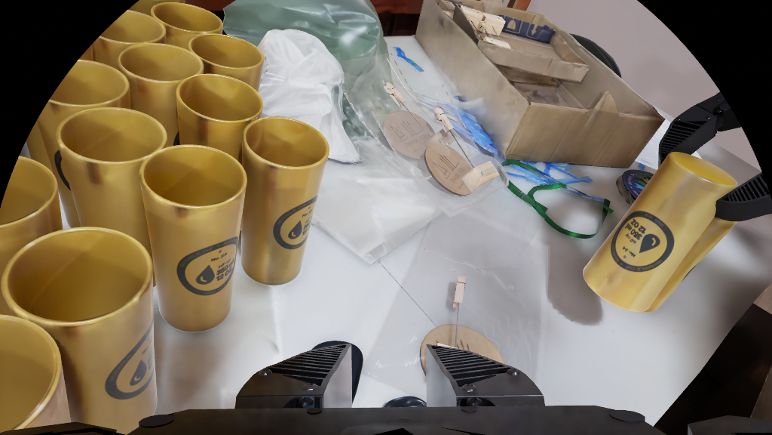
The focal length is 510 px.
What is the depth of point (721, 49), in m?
0.01
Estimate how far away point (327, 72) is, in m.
0.57
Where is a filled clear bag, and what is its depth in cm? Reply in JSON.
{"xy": [440, 138], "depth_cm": 65.1}
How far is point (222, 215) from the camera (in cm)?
32.8
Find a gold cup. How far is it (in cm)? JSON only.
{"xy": [281, 189], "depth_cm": 38.0}
